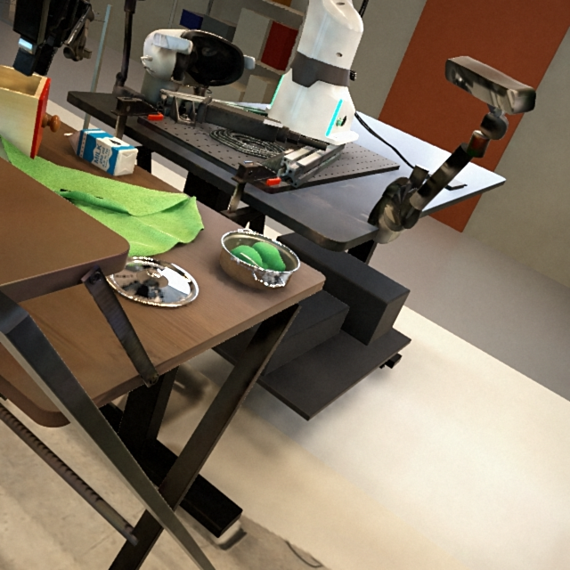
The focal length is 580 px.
Given the headset at (223, 57) and the blue white milk carton, return the one farther from the camera. headset
Figure out the length of the blue white milk carton. Give it in centimeters. 10.2
Please tell me how long the headset at (223, 57) is. Give it in centimeters. 22.2
camera to the long black box at (264, 126) distance pls
Give it in centimeters. 105.3
